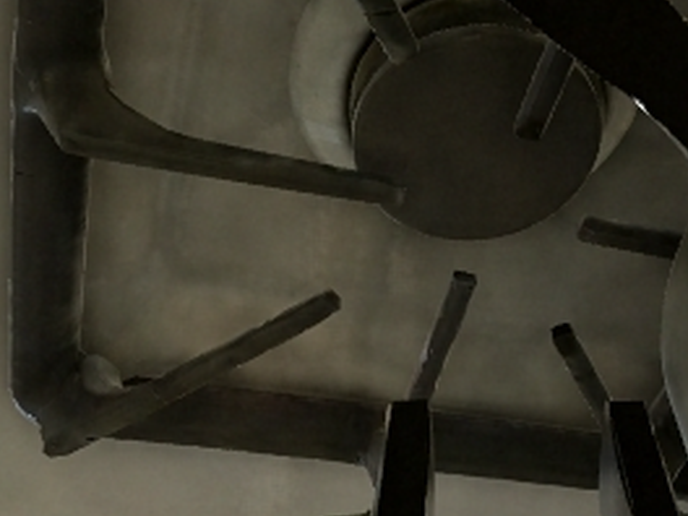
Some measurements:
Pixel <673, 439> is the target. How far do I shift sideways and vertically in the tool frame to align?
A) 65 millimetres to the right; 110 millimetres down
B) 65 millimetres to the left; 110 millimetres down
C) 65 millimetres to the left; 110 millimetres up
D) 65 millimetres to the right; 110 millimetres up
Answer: A
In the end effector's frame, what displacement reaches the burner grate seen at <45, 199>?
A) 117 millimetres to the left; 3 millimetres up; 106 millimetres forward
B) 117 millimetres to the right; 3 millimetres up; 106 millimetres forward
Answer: A
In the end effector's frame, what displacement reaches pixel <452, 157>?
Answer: 12 millimetres to the left; 8 millimetres up; 123 millimetres forward
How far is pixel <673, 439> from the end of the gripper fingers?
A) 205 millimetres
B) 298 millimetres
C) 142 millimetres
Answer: A
